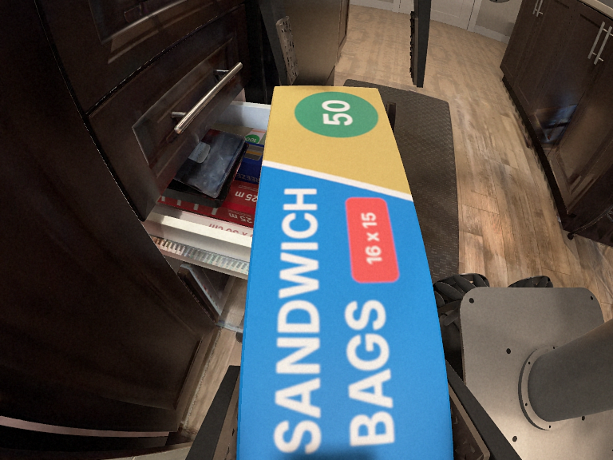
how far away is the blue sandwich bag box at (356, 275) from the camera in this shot 0.101 meters.
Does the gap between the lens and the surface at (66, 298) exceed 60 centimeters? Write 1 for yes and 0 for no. 0
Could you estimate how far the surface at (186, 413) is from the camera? 0.674 meters.
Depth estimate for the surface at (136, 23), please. 0.244 meters.
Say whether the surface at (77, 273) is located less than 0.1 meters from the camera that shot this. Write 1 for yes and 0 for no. 0
